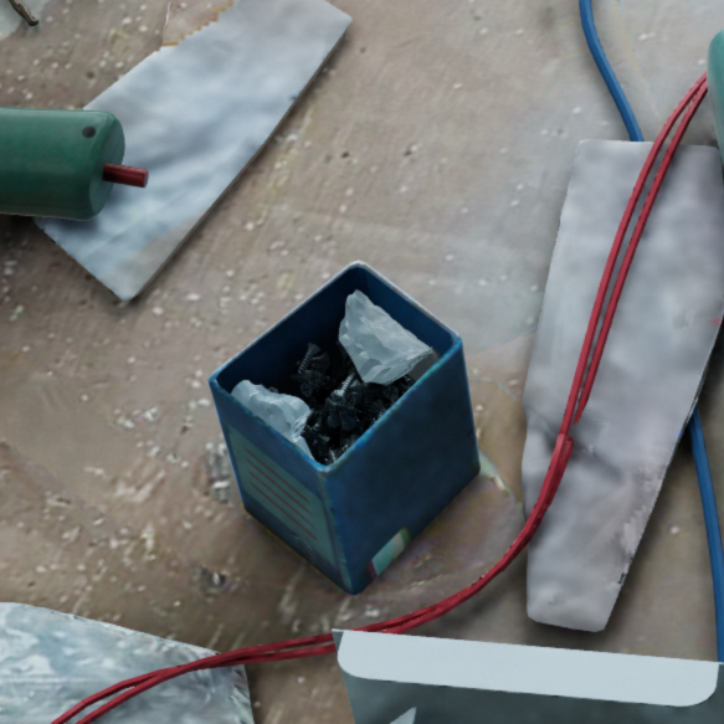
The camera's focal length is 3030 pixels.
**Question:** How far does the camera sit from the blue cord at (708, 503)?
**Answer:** 1150 mm.

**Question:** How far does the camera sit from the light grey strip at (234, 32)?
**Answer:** 1299 mm.

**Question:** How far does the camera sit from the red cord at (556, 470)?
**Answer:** 1156 mm.

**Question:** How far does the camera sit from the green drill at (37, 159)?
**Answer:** 1225 mm.

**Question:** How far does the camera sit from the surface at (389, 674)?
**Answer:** 942 mm.

